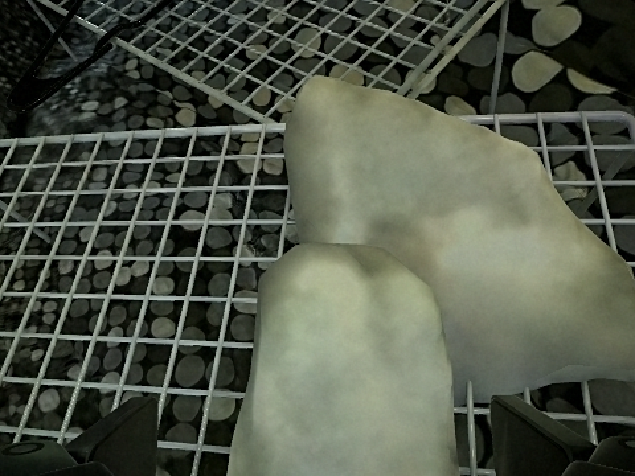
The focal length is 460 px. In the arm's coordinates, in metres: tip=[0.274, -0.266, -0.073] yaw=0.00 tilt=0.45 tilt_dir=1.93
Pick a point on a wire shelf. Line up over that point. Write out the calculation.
Wire shelf: pixel (180, 131)
Where the gripper would land: (337, 429)
Offset right in the image: about -0.126 m
Offset up in the image: about 0.222 m
Image right, in the arm's axes = (cos(yaw), sin(yaw)) = (cos(0.00), sin(0.00)) = (1.000, 0.000)
Image up, in the arm's axes = (-sin(yaw), cos(yaw)) = (0.000, 1.000)
Move = offset right * image right + offset up * image up = -0.126 * (1.000, 0.000) + 0.222 * (0.000, 1.000) = (-0.126, 0.222) m
Goal = tip + move = (0.274, -0.266) + (-0.126, 0.222) = (0.148, -0.044) m
Length of the move = sqrt((-0.126)^2 + 0.222^2) = 0.255 m
Already lined up (within 0.02 m)? 0.255 >= 0.02, so no
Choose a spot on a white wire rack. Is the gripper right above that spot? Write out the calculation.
White wire rack: pixel (200, 86)
Where the gripper would land: (337, 429)
Offset right in the image: about -0.130 m
Offset up in the image: about 0.298 m
Image right, in the arm's axes = (cos(yaw), sin(yaw)) = (cos(0.00), sin(0.00)) = (1.000, 0.000)
Image up, in the arm's axes = (-sin(yaw), cos(yaw)) = (0.000, 1.000)
Move = offset right * image right + offset up * image up = -0.130 * (1.000, 0.000) + 0.298 * (0.000, 1.000) = (-0.130, 0.298) m
Goal = tip + move = (0.274, -0.266) + (-0.130, 0.298) = (0.144, 0.032) m
Length of the move = sqrt((-0.130)^2 + 0.298^2) = 0.325 m
Lined up (within 0.02 m)? 0.325 >= 0.02, so no
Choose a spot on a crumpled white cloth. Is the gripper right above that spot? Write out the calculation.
Crumpled white cloth: pixel (443, 265)
Where the gripper would land: (337, 429)
Offset right in the image: about 0.049 m
Offset up in the image: about 0.081 m
Image right, in the arm's axes = (cos(yaw), sin(yaw)) = (cos(0.00), sin(0.00)) = (1.000, 0.000)
Image up, in the arm's axes = (-sin(yaw), cos(yaw)) = (0.000, 1.000)
Move = offset right * image right + offset up * image up = 0.049 * (1.000, 0.000) + 0.081 * (0.000, 1.000) = (0.049, 0.081) m
Goal = tip + move = (0.274, -0.266) + (0.049, 0.081) = (0.323, -0.185) m
Length of the move = sqrt(0.049^2 + 0.081^2) = 0.095 m
Lined up (within 0.02 m)? 0.095 >= 0.02, so no
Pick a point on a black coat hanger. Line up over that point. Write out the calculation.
Black coat hanger: pixel (40, 91)
Where the gripper would land: (337, 429)
Offset right in the image: about -0.283 m
Offset up in the image: about 0.306 m
Image right, in the arm's axes = (cos(yaw), sin(yaw)) = (cos(0.00), sin(0.00)) = (1.000, 0.000)
Image up, in the arm's axes = (-sin(yaw), cos(yaw)) = (0.000, 1.000)
Move = offset right * image right + offset up * image up = -0.283 * (1.000, 0.000) + 0.306 * (0.000, 1.000) = (-0.283, 0.306) m
Goal = tip + move = (0.274, -0.266) + (-0.283, 0.306) = (-0.009, 0.040) m
Length of the move = sqrt((-0.283)^2 + 0.306^2) = 0.417 m
Already lined up (within 0.02 m)? 0.417 >= 0.02, so no
